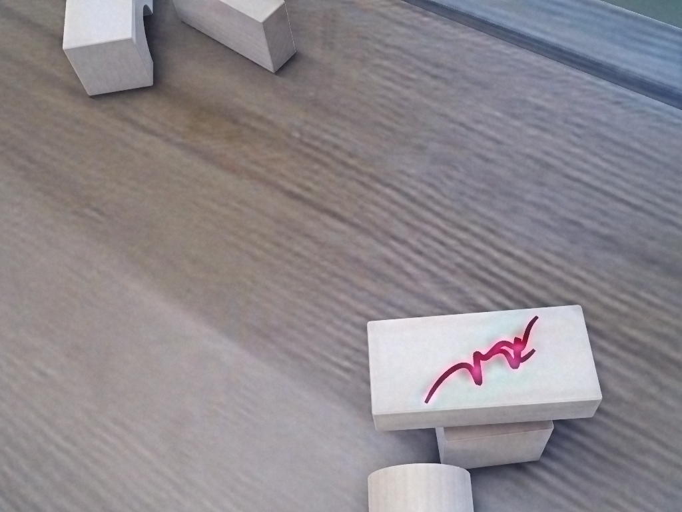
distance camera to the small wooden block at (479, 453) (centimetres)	22.6
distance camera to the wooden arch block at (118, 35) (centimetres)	31.4
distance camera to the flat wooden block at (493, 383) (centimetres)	20.5
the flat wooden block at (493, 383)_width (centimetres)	3.1
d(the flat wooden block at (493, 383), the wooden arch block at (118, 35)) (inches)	8.3
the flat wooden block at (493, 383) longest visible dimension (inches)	2.4
